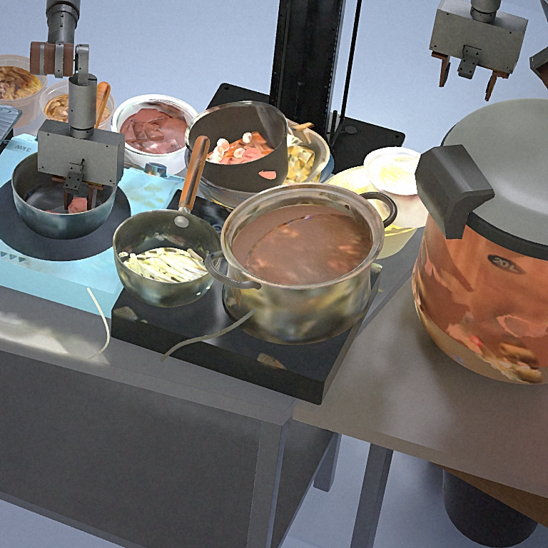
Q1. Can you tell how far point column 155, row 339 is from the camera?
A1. From the lens, point column 155, row 339 is about 285 cm away.

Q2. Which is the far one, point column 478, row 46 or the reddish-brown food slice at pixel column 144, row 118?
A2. Of point column 478, row 46 and the reddish-brown food slice at pixel column 144, row 118, the camera is farther from the reddish-brown food slice at pixel column 144, row 118.

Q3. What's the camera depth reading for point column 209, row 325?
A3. Looking through the camera, point column 209, row 325 is about 284 cm away.

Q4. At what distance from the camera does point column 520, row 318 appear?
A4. The depth at point column 520, row 318 is 277 cm.

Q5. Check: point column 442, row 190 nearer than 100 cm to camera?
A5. No

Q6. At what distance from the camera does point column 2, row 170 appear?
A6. From the lens, point column 2, row 170 is about 306 cm away.

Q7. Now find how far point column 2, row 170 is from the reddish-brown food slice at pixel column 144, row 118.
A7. Taking depth into account, the reddish-brown food slice at pixel column 144, row 118 and point column 2, row 170 are 31 cm apart.

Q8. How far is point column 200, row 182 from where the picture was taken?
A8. The camera's distance to point column 200, row 182 comes out to 306 cm.

